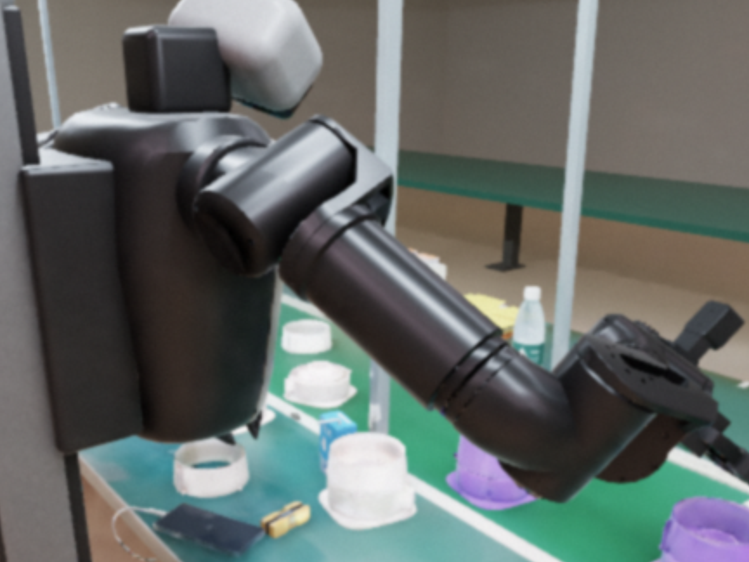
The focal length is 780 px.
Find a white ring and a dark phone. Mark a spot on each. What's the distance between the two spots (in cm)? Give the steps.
White ring: pixel (217, 483), depth ≈ 127.0 cm
Dark phone: pixel (186, 524), depth ≈ 117.9 cm
Offset in the image plane ≈ 6.0 cm
Depth offset = 127.0 − 117.9 = 9.1 cm
Straight-line distance = √(offset in the image plane² + depth offset²) = √(6.0² + 9.1²) = 10.9 cm
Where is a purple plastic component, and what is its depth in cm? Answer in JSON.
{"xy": [734, 555], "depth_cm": 97.8}
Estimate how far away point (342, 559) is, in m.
1.11
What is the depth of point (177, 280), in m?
0.73
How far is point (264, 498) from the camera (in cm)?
126.8
